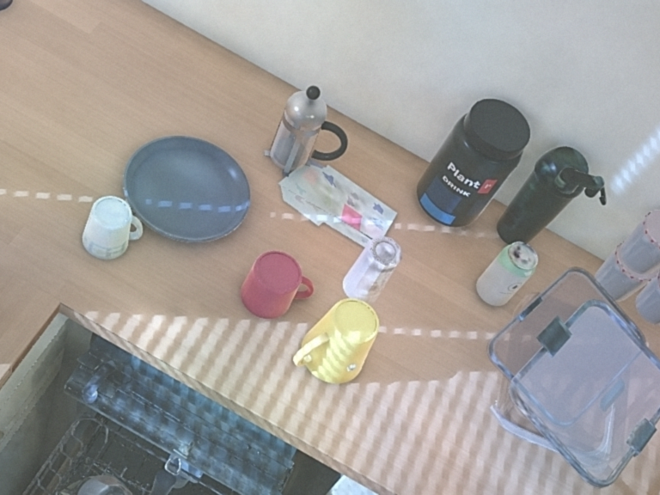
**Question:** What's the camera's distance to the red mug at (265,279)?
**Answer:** It's roughly 5.3 ft from the lens.

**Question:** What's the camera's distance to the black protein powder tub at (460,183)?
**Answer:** It's roughly 5.8 ft from the lens.

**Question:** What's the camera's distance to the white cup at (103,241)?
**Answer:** It's roughly 5.2 ft from the lens.

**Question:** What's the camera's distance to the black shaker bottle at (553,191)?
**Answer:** It's roughly 5.8 ft from the lens.

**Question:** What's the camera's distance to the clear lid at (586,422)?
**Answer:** It's roughly 5.4 ft from the lens.

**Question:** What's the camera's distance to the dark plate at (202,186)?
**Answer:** It's roughly 5.8 ft from the lens.

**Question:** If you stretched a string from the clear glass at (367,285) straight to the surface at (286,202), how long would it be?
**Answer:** Around 0.7 ft.

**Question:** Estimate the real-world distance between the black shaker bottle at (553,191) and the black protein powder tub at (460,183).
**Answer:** My estimate is 0.5 ft.

